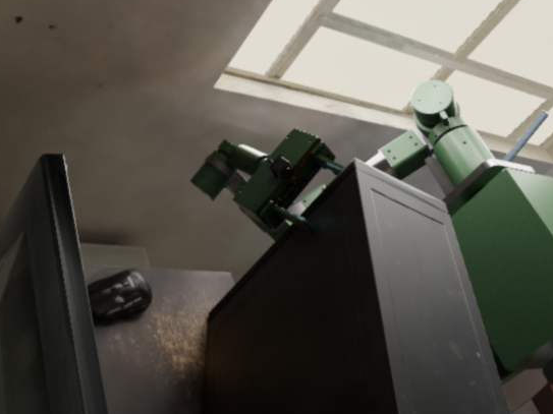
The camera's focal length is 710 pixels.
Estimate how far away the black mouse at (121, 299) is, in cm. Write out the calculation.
Actual span: about 6.6 cm
Edges: (116, 273), (124, 315)
Apparent span = sqrt((124 - 116)^2 + (315 - 273)^2) = 43 px
Distance from the camera = focal length * actual span / apparent span = 710 * 6.6 / 43 = 109.0 cm
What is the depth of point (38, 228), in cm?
69.2
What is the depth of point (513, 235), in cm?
118.6
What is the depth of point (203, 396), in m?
1.084
